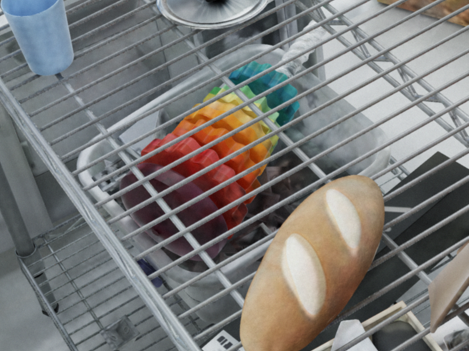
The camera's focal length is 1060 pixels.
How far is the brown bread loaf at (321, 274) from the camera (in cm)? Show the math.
Actual size: about 5.8 cm
Endpoints: (270, 242), (352, 294)
Size in pixels = sqrt((352 - 270)^2 + (294 - 242)^2) = 97 px
Depth = focal length * actual size / size in pixels = 1060 * 5.8 / 97 = 63.4 cm
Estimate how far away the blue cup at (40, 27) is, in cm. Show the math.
Actual size: about 4.4 cm
Endpoints: (16, 39), (66, 15)
Size in pixels = sqrt((66 - 16)^2 + (39 - 15)^2) = 55 px
Depth = focal length * actual size / size in pixels = 1060 * 4.4 / 55 = 84.8 cm
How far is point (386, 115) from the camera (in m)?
1.80
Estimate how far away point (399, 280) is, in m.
0.67
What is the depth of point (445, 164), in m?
0.73
